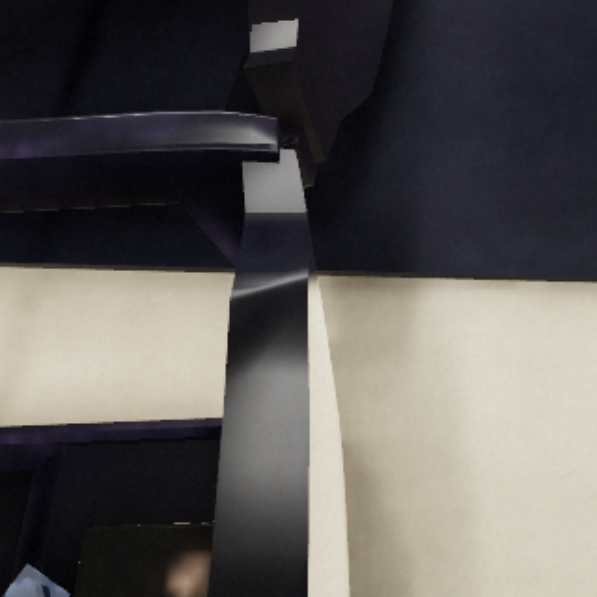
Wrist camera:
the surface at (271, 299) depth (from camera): 7 cm.
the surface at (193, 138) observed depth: 9 cm.
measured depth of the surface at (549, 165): 13 cm.
